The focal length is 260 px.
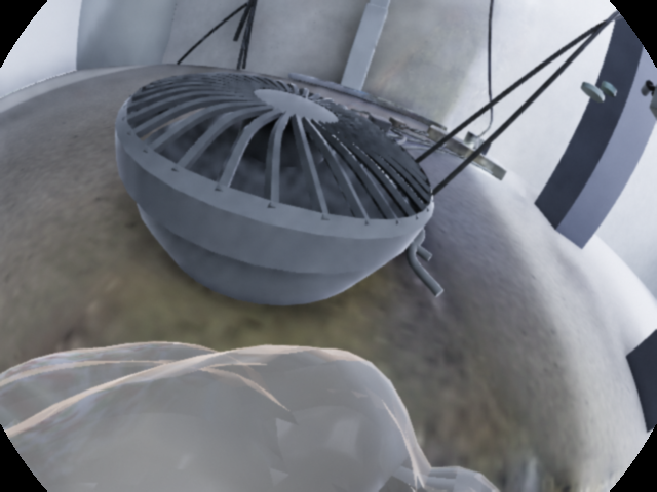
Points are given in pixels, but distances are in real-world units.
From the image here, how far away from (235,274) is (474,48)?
3.642 ft

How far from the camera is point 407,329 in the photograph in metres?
0.148

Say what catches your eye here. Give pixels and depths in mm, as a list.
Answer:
- floor fan (236,217): 74 mm

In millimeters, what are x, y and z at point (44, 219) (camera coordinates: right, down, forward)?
(-231, -21, 116)

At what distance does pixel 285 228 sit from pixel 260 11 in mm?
1230

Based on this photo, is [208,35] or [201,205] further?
[208,35]

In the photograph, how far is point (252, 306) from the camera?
0.433 ft

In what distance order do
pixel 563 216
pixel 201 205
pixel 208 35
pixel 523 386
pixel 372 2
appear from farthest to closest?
pixel 208 35
pixel 372 2
pixel 563 216
pixel 523 386
pixel 201 205

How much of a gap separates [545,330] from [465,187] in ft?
0.980

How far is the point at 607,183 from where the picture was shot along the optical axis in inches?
13.33

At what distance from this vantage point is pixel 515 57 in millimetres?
614

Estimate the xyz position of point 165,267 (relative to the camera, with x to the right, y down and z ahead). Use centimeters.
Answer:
(-9.7, 1.3, 13.2)

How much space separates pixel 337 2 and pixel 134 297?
1.136m

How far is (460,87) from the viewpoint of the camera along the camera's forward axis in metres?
0.770

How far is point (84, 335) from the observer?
8.3 centimetres

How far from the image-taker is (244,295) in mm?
123

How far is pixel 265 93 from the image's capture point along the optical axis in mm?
135

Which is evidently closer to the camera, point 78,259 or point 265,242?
point 265,242
